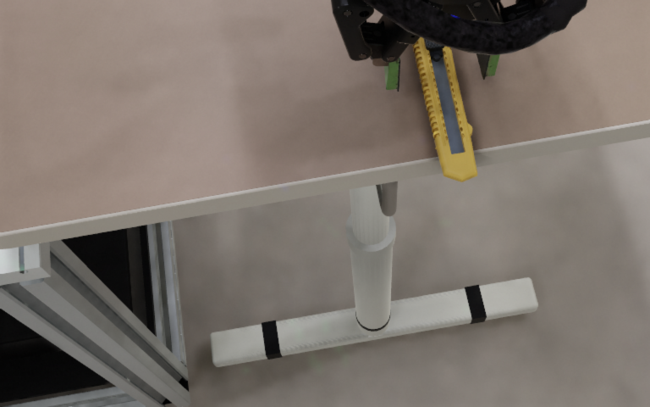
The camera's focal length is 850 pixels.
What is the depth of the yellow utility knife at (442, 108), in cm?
56.7
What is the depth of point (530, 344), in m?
1.401
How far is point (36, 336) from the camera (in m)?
1.218
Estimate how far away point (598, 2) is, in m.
0.613
